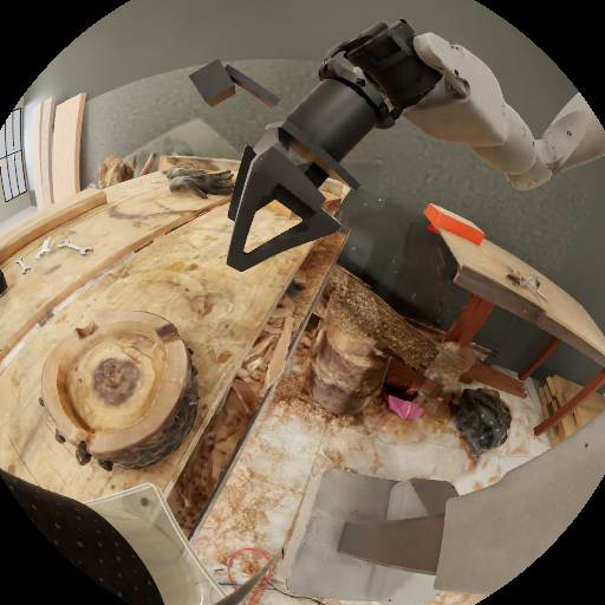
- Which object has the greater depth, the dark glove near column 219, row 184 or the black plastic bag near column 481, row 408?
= black plastic bag
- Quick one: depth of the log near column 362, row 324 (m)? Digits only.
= 0.835
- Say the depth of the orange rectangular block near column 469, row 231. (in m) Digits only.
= 0.880
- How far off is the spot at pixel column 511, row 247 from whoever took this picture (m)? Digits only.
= 1.087
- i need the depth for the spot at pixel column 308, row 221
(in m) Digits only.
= 0.139
